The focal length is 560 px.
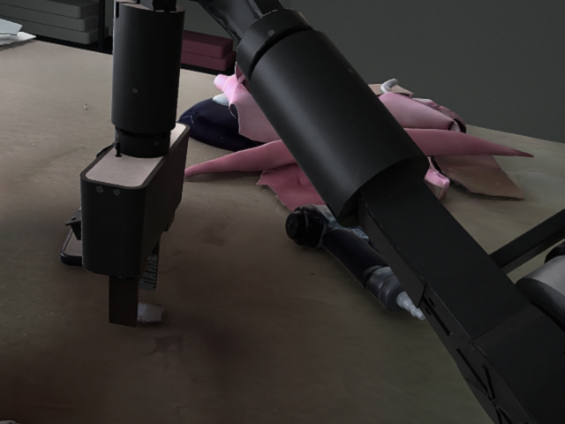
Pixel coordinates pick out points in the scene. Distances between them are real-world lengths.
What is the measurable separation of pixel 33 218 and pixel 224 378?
32.0cm

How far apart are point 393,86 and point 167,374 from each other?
1.007 metres

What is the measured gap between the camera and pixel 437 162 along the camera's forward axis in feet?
3.308

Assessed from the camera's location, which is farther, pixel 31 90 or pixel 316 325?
pixel 31 90

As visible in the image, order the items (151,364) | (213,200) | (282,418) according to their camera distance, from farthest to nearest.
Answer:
1. (213,200)
2. (151,364)
3. (282,418)

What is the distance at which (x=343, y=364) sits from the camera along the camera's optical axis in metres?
0.502

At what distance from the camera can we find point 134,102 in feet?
1.301

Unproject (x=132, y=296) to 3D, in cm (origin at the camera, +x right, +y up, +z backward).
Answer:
(-12.3, -6.9, -46.1)

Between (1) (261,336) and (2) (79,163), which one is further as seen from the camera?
(2) (79,163)

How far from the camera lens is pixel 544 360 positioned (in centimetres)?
22.7

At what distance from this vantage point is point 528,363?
0.228 metres

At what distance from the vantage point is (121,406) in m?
0.418

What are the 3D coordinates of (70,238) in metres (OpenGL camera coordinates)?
(-0.224, -0.028, -0.591)

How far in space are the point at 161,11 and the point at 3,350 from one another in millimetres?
293

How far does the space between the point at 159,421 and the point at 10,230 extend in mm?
313

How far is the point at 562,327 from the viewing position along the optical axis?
0.241 m

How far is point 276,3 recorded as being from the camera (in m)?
0.361
